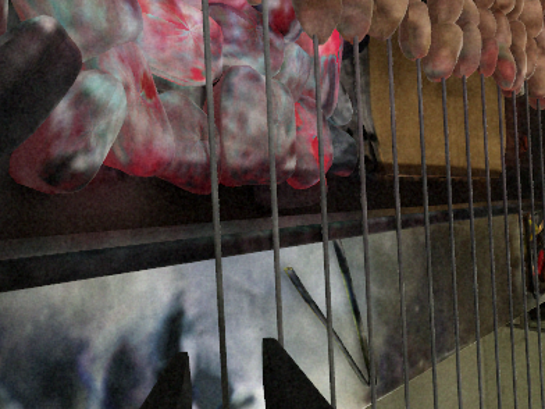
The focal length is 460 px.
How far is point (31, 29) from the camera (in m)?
0.138
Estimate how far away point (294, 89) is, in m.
0.252
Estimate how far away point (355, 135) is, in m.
0.341
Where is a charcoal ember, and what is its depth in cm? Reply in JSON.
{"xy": [135, 152], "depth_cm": 18.8}
